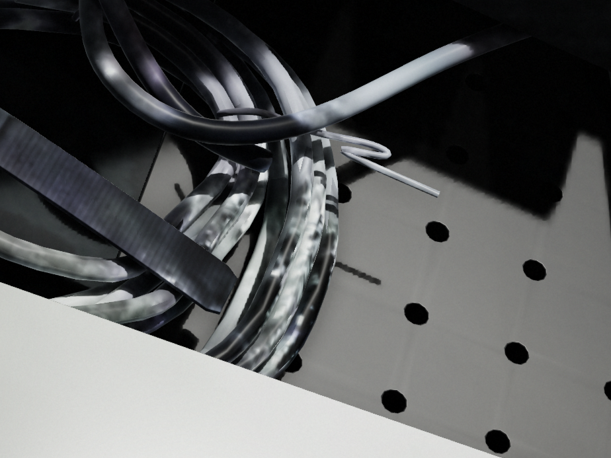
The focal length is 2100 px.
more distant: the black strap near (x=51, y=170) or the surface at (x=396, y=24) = the surface at (x=396, y=24)
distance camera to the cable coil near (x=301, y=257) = 46.3 centimetres
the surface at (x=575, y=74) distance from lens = 54.7 centimetres
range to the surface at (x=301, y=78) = 51.7 centimetres
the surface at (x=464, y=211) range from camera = 50.9 centimetres
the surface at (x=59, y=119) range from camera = 48.7 centimetres
